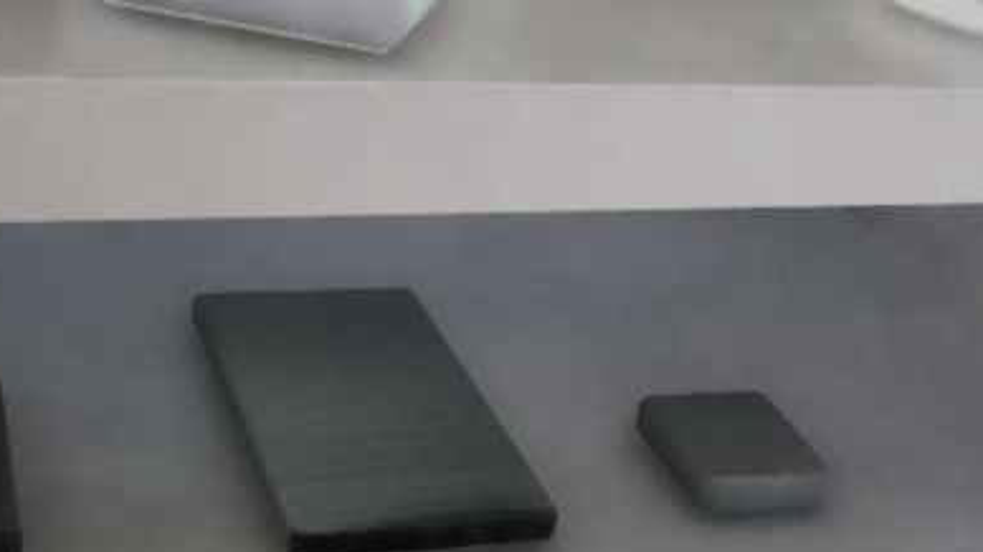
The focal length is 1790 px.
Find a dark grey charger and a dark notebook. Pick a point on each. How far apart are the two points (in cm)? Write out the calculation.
Dark grey charger: at (733, 444), depth ≈ 69.0 cm
Dark notebook: at (383, 376), depth ≈ 70.4 cm
Difference across the image ≈ 13.9 cm
Depth difference = 70.4 − 69.0 = 1.4 cm
Straight-line distance = √(difference across the image² + depth difference²) = √(13.9² + 1.4²) = 14.0 cm
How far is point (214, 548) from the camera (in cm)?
60.7
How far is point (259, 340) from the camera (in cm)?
71.7
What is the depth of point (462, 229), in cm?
89.1
